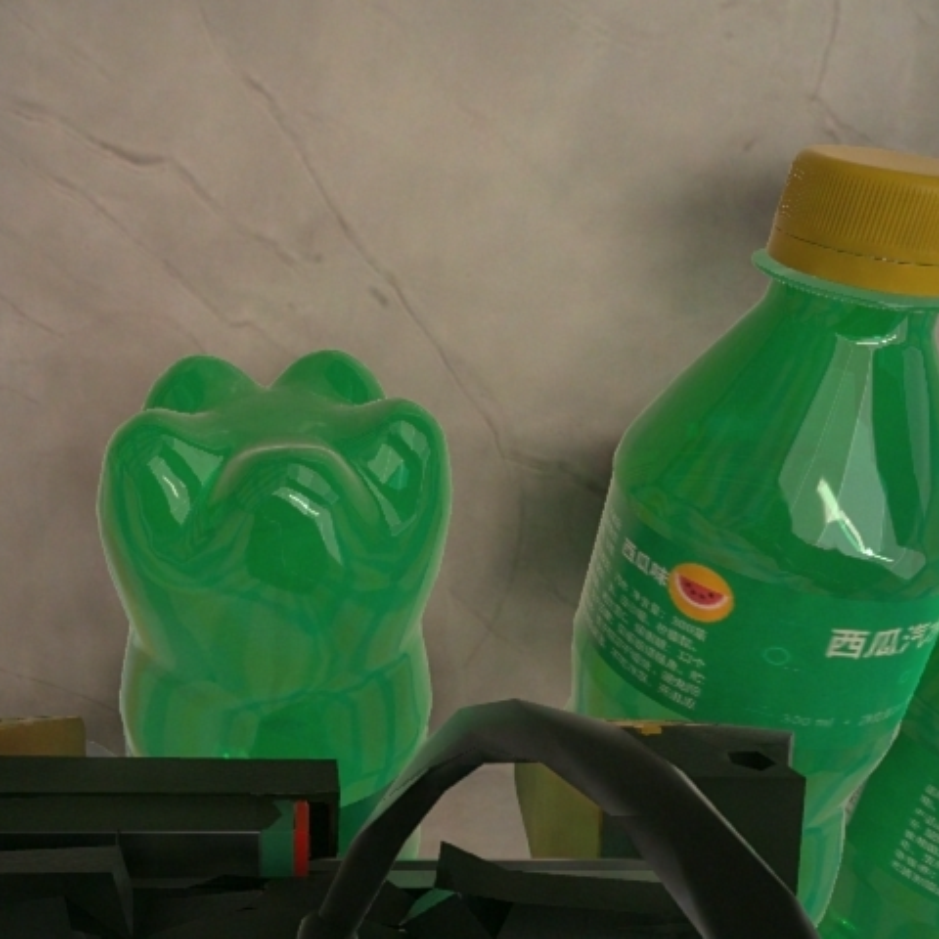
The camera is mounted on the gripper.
Estimate how much forward motion is left before the fingertips come level with the spot at 118,415. Measure in cm. Answer in JSON.
Answer: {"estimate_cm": 2.0}
Figure out if the end effector must move up or down in its own image frame to point at the spot at 118,415. Answer in JSON.
Answer: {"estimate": "up"}
How far is it, along the gripper's heading, from the fingertips to the spot at 552,259? Measure in cm. Answer in JSON.
Answer: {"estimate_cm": 1.0}
